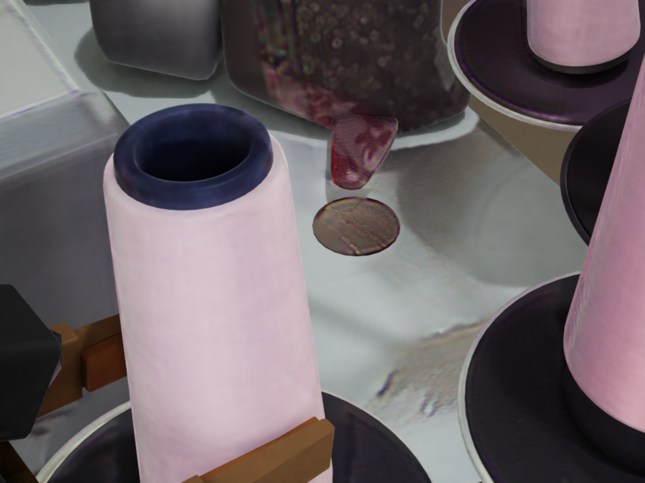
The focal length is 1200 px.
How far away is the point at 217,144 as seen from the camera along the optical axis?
0.851 ft

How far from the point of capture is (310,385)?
28.1 cm

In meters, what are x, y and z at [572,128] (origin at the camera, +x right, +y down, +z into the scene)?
(0.106, -0.048, 0.510)

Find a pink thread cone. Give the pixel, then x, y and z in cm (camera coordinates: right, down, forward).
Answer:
(223,381), at (-2.1, 3.0, 26.0)

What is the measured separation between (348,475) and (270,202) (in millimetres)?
126

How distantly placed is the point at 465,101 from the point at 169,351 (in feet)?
1.503

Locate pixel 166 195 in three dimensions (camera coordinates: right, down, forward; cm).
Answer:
(-3.1, -0.9, 23.5)

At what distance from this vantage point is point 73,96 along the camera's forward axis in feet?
1.183

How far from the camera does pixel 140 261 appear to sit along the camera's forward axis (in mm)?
245

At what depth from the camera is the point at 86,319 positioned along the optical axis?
0.383 metres

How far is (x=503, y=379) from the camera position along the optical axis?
367 millimetres

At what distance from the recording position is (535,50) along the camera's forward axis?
52.8cm

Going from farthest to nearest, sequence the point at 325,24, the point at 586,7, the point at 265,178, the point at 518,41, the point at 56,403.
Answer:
1. the point at 325,24
2. the point at 518,41
3. the point at 586,7
4. the point at 56,403
5. the point at 265,178

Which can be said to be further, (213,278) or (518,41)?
(518,41)

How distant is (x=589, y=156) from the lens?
472 millimetres

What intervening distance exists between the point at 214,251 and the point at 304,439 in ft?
0.187

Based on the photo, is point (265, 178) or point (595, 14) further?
point (595, 14)

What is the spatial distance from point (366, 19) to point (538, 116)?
16.2 cm
